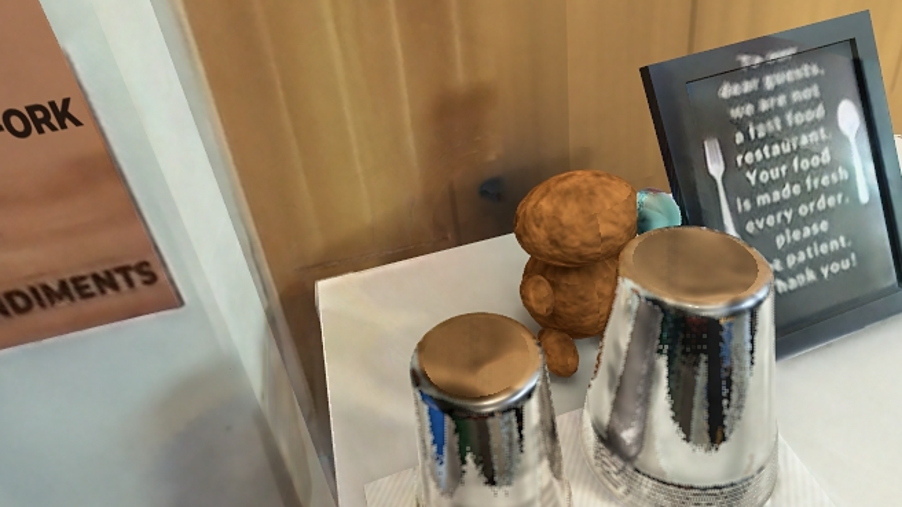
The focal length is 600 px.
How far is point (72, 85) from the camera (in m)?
0.277
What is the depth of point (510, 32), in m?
0.424
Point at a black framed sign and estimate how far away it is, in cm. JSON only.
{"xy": [800, 175], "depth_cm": 32.9}
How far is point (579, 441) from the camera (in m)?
0.304
